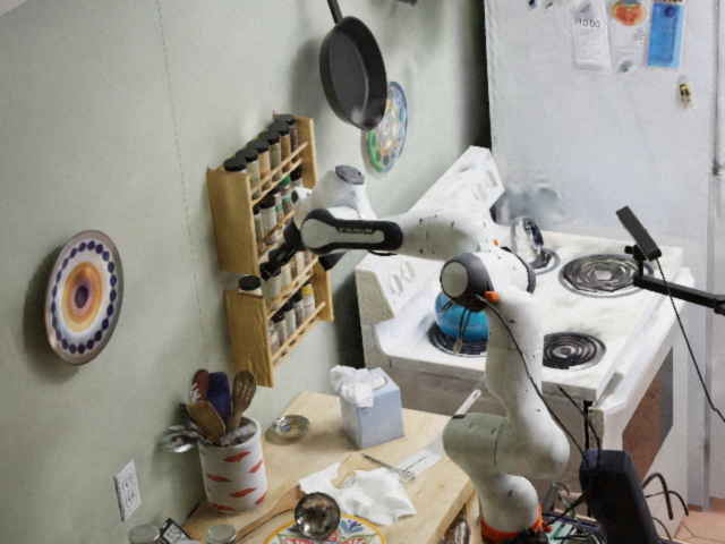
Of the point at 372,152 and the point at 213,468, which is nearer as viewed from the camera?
the point at 213,468

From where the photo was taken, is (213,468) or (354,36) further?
(354,36)

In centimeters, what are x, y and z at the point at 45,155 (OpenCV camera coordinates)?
(-57.5, -21.1, 300.9)

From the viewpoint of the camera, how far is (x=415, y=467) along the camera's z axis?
3.75m

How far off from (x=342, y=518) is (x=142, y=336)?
60.0 cm

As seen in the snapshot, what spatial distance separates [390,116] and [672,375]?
1079 millimetres

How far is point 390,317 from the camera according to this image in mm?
4135

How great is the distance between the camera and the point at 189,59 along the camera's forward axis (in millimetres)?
3414

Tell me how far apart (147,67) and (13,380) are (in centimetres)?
69.0

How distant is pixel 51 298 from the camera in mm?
3033

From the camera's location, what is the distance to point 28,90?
2.94 meters

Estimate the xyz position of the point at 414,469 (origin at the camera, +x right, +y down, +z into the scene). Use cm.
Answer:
(11.6, 44.6, 373.8)

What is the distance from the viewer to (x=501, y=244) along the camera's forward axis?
15.403ft

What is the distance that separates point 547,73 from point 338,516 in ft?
5.21

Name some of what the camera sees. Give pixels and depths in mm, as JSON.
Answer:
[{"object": "wooden spice shelf", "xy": [223, 188], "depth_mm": 3533}, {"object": "ladle", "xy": [320, 512], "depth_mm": 3567}, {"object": "crumpled white paper towel", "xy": [378, 499], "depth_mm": 3603}, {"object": "blue tissue box", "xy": [364, 387], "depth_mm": 3806}, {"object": "hanging pan", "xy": [347, 43], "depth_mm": 3931}, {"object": "slotted wooden spoon", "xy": [244, 402], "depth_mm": 3657}]

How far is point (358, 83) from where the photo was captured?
3956 millimetres

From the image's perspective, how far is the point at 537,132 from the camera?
4.67 meters

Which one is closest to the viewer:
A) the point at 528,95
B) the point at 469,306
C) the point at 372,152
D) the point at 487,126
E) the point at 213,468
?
the point at 469,306
